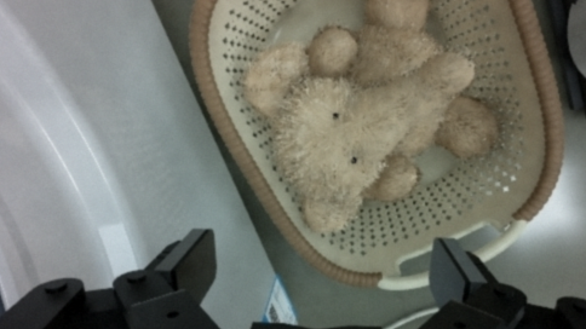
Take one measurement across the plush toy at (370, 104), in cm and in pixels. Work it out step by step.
Actual size ≈ 17.3 cm
Opposite edges: (271, 154), (471, 55)
Size in the image = √((471 - 271)² + (154 - 55)²) = 223 px
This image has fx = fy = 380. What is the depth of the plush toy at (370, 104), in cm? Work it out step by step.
Distance from the camera = focal length · actual size / size in the image = 380 · 17.3 / 223 = 29.5 cm
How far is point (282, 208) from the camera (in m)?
0.328
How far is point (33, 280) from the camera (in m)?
0.192
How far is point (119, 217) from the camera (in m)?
0.243
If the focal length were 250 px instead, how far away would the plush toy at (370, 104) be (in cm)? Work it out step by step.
Distance from the camera = focal length · actual size / size in the image = 250 · 17.3 / 223 = 19.4 cm
